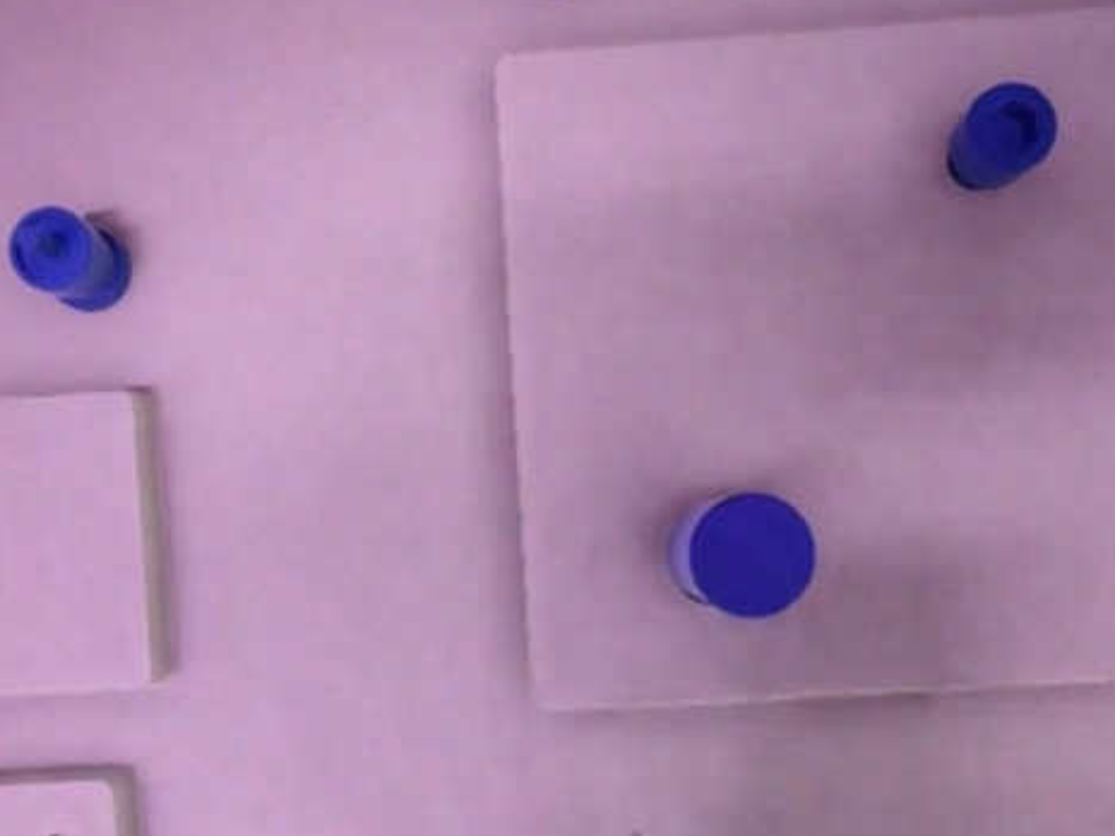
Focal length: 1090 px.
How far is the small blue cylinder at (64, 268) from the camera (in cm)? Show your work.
True size: about 1.3 cm
Edge pixels: (52, 294), (88, 223)
Size in pixels = sqrt((88 - 52)^2 + (294 - 223)^2) = 80 px
Distance = focal length * true size / size in pixels = 1090 * 1.3 / 80 = 17.7 cm
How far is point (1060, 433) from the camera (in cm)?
17.2
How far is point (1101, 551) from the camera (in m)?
0.17
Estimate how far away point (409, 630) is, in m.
0.19
